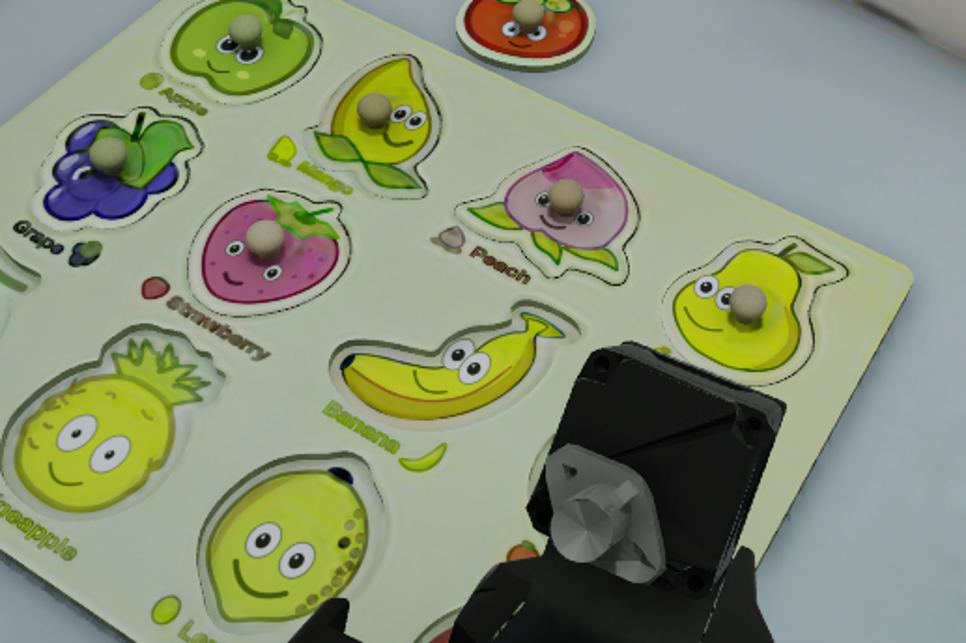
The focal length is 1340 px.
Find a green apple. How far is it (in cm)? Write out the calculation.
Pixel: (230, 55)
Edge pixels: (174, 80), (304, 15)
Apparent size = sqrt((304 - 174)**2 + (80 - 15)**2) = 145 px
Physical size ~ 5.4 cm
Distance from the camera = focal length * physical size / apparent size = 1340 * 5.4 / 145 = 49.9 cm
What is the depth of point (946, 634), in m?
0.371
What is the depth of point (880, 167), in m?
0.485
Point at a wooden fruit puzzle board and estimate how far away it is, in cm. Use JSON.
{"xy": [200, 457], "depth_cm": 38.6}
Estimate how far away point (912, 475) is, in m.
0.403
